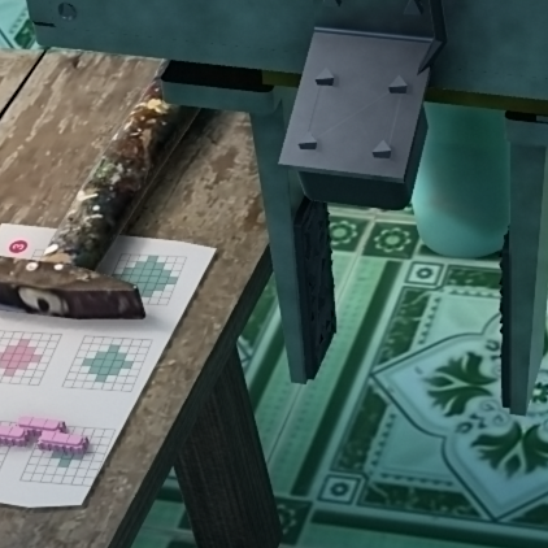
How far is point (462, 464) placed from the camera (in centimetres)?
126.4

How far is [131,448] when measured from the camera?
909mm

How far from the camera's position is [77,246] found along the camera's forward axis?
0.99 meters

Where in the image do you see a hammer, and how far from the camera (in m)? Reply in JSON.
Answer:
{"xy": [95, 229], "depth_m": 0.996}

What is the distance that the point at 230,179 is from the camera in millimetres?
1040

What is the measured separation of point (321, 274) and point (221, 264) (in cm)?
47.7

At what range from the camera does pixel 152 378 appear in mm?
940

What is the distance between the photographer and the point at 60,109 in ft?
3.64

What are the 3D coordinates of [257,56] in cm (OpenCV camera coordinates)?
(-0.4, -4.8, 45.1)

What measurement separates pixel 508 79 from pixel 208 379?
0.53 m

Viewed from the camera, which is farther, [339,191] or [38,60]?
[38,60]

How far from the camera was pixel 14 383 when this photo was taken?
950mm

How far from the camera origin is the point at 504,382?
0.50 metres

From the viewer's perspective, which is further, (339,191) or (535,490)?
(535,490)

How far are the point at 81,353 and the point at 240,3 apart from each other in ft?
1.74

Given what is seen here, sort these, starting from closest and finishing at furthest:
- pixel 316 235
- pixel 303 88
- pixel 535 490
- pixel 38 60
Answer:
pixel 303 88, pixel 316 235, pixel 38 60, pixel 535 490

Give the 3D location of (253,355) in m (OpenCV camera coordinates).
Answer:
(-0.014, 0.055, 1.368)

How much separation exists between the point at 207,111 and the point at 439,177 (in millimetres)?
304
